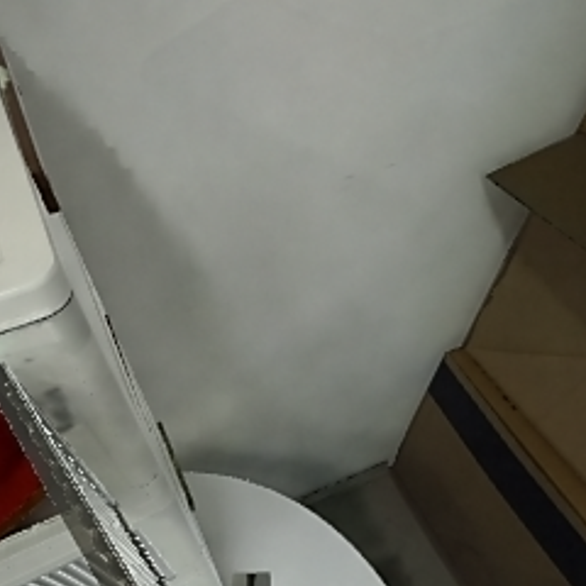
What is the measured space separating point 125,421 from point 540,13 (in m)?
0.664

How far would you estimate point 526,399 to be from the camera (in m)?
1.037

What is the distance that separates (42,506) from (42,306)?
28.8 centimetres

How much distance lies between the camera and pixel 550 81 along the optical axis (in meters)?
0.719

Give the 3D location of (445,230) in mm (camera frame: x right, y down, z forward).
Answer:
(258, -95, 857)

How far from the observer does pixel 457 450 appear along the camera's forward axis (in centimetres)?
124.1

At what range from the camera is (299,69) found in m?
0.538

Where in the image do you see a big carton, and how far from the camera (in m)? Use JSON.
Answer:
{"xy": [499, 487], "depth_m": 1.110}

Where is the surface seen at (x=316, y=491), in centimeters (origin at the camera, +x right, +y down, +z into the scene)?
(7.2, 68.7, 157.6)

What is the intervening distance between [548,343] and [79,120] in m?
0.899

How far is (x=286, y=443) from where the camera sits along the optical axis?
3.935ft

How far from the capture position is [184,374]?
816 millimetres

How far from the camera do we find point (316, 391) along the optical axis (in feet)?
3.513

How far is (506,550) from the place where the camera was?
1.179 meters
